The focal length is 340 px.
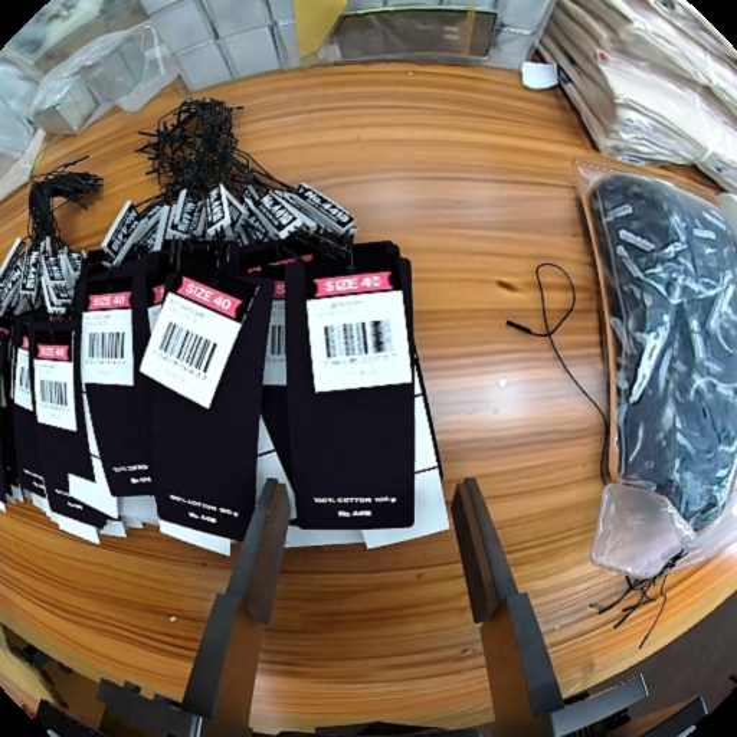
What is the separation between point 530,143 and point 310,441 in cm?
23.3

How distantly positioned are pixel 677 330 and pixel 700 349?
0.073 feet

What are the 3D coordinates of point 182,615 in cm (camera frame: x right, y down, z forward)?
(-11.4, 15.2, 14.4)

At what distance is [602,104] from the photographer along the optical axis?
13.7 centimetres

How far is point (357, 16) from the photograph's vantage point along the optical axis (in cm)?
13.4

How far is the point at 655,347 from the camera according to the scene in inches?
5.15

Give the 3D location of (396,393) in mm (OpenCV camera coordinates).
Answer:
(11, 10, 127)

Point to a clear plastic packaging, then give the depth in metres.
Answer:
(140, 65), 0.140 metres

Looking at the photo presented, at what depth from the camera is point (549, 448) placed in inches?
6.18

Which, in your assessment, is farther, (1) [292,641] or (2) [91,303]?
(1) [292,641]

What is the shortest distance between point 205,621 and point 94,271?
20.8 cm

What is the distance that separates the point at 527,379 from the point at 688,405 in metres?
0.105

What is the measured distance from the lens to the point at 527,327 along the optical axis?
0.163 meters

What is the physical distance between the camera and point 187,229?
12.9 cm

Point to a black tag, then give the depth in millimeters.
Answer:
(353,374), 124 millimeters

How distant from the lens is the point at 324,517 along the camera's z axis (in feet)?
0.421

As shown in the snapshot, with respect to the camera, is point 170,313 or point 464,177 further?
point 464,177

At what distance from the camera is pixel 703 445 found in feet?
0.378

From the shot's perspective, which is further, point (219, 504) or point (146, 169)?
point (146, 169)
